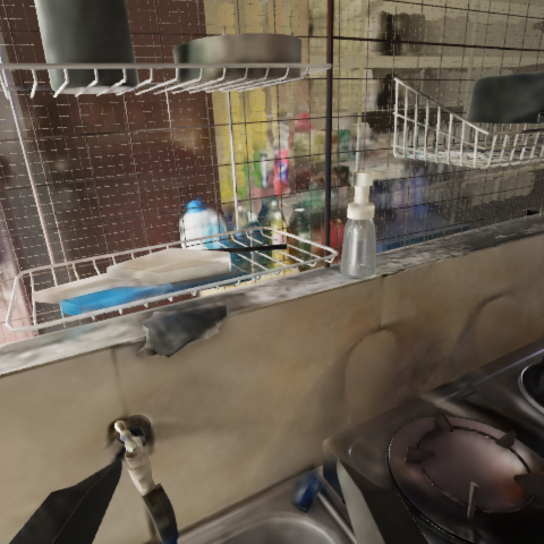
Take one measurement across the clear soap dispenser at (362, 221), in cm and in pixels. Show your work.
Real span ≈ 16.9 cm
Opposite edges: (356, 277), (369, 171)
Apparent span = √((369 - 356)² + (277 - 171)²) = 107 px
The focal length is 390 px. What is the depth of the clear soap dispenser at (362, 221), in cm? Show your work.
Depth = focal length · real span / apparent span = 390 · 16.9 / 107 = 61.6 cm
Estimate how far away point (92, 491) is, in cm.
13.3
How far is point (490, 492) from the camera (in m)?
0.533
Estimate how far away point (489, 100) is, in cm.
62.7
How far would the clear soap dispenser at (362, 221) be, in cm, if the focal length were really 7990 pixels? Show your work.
Depth = focal length · real span / apparent span = 7990 · 16.9 / 107 = 1262.0 cm
